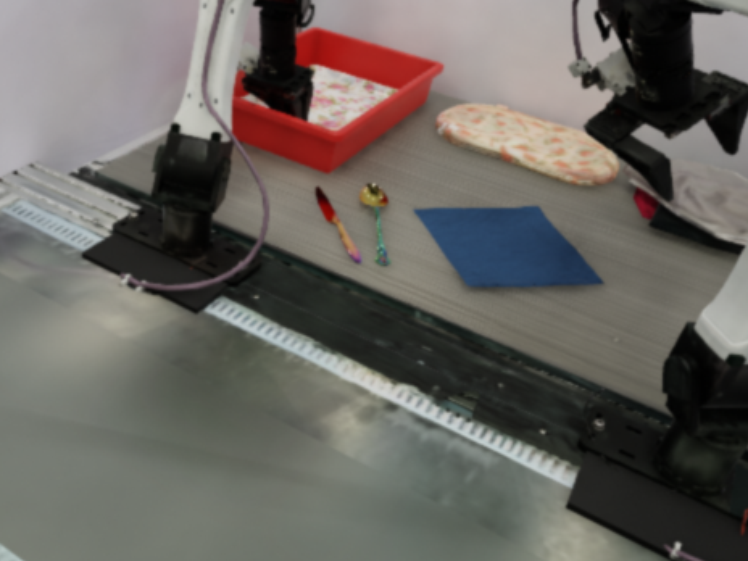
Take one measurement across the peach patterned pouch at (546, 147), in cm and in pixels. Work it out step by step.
True size ≈ 31.4 cm
Endpoints: (441, 112), (617, 171)
Apparent size = √((617 - 441)² + (171 - 112)²) = 186 px
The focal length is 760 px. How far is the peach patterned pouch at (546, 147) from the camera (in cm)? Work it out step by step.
Distance from the camera = focal length · true size / apparent size = 760 · 31.4 / 186 = 128.3 cm
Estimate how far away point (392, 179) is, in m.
1.212
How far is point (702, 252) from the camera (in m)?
1.115
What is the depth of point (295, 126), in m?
1.176
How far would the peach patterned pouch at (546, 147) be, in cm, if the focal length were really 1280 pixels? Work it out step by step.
Distance from the camera = focal length · true size / apparent size = 1280 · 31.4 / 186 = 216.1 cm
